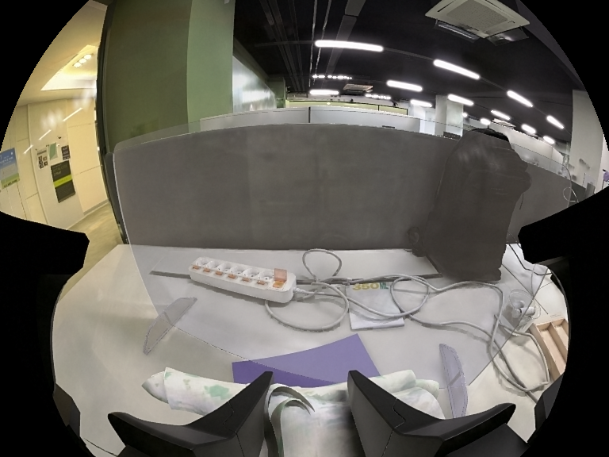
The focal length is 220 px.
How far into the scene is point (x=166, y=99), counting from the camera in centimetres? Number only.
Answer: 115.4
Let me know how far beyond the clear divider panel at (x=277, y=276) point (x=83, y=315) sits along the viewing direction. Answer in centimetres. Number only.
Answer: 10.6
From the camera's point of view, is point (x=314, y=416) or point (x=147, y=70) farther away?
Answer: point (x=147, y=70)
